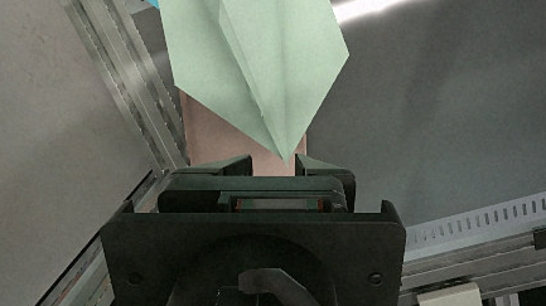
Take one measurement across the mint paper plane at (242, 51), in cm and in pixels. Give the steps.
True size ≈ 13.2 cm
Opposite edges: (171, 67), (341, 31)
Size in pixels = √((341 − 171)² + (67 − 31)²) = 174 px
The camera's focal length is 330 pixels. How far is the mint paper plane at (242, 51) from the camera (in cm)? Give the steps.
Distance from the camera = focal length × true size / size in pixels = 330 × 13.2 / 174 = 25.0 cm
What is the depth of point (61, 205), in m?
0.264
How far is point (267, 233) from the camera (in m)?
0.109
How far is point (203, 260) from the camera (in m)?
0.103
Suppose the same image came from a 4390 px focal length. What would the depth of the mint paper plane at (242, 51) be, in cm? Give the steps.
Distance from the camera = focal length × true size / size in pixels = 4390 × 13.2 / 174 = 333.0 cm
